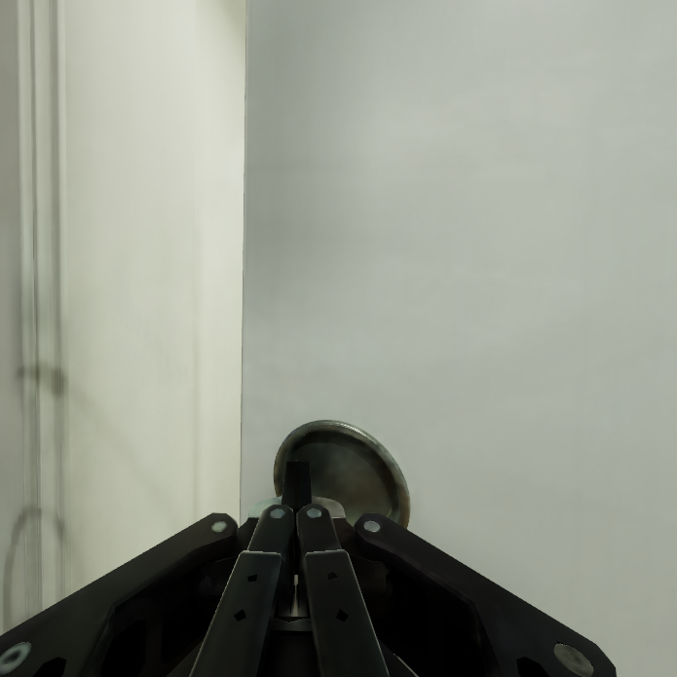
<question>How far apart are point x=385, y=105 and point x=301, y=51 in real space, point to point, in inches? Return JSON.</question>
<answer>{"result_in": 1.9}</answer>
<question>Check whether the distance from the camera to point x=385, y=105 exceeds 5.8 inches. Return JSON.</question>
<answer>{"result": false}</answer>
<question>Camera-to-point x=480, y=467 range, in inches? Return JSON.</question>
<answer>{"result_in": 5.3}</answer>
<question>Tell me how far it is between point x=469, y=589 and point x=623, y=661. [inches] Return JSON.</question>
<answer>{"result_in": 3.6}</answer>
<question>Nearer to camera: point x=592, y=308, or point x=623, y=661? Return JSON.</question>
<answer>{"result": "point x=592, y=308"}</answer>
